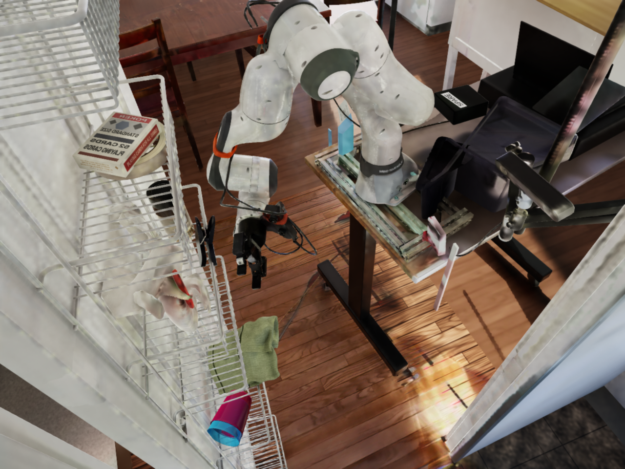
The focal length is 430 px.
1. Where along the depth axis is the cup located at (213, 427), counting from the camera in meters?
0.93 m
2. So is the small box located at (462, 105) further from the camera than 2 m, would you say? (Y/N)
N
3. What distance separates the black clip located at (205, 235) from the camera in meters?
0.61 m
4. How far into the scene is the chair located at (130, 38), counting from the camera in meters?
1.94 m
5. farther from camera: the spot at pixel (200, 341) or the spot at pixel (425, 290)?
the spot at pixel (425, 290)
